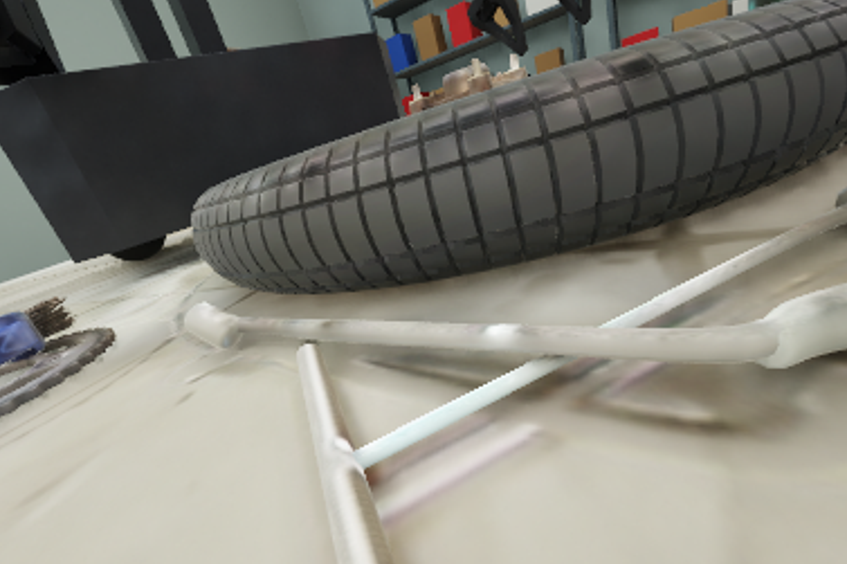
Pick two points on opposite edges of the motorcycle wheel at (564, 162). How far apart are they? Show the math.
Physical span ~ 7.7 cm
Edge pixels: (537, 74), (590, 246)
Span in pixels = sqrt((590 - 537)**2 + (246 - 74)**2) = 180 px
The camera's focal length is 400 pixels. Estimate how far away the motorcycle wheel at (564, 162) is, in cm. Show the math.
Distance = focal length * physical span / span in pixels = 400 * 7.7 / 180 = 17.1 cm
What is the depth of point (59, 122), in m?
0.468
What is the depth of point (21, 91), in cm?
45.4
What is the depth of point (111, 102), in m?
0.492
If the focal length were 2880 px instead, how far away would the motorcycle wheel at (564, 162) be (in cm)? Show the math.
Distance = focal length * physical span / span in pixels = 2880 * 7.7 / 180 = 123.2 cm
